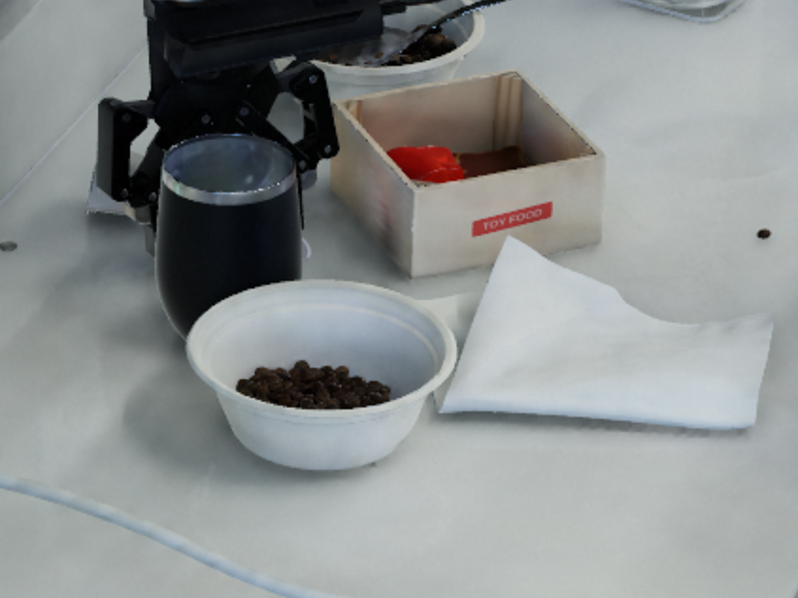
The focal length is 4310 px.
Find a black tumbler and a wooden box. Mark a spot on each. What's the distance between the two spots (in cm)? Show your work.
Black tumbler: at (227, 195), depth ≈ 250.0 cm
Wooden box: at (572, 193), depth ≈ 267.0 cm
Difference in the image plane ≈ 20.6 cm
Depth difference = 267.0 − 250.0 = 17.0 cm
Total distance = √(difference in the image plane² + depth difference²) = √(20.6² + 17.0²) = 26.7 cm
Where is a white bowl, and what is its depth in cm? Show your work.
Location: (399, 334)
Edges: (198, 374), (448, 374)
Size in pixels = 448 − 198 = 250 px
Real size ≈ 14.3 cm
Distance from the camera = focal length × real size ÷ size in pixels = 4310 × 14.3 ÷ 250 = 246.5 cm
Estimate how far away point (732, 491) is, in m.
2.465
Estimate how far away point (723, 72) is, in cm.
290.7
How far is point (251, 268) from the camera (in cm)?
252.6
